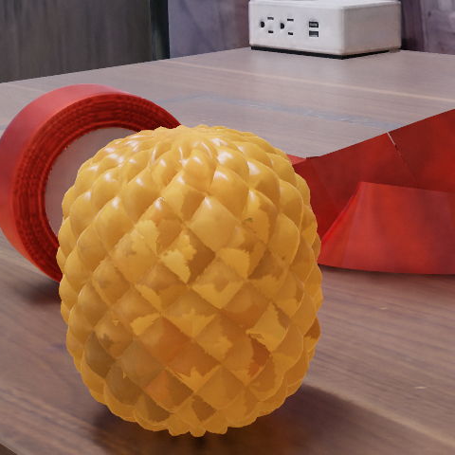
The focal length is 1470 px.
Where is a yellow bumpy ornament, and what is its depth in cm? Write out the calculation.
Position in the image: (210, 278)
Edges: (182, 125), (197, 436)
Span in pixels = √((197 - 182)² + (436 - 125)²) = 311 px
True span ≈ 10.1 cm
Distance = focal length · true span / span in pixels = 1470 · 10.1 / 311 = 47.7 cm
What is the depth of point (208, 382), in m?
0.455
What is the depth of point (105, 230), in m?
0.451
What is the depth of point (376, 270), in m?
0.650
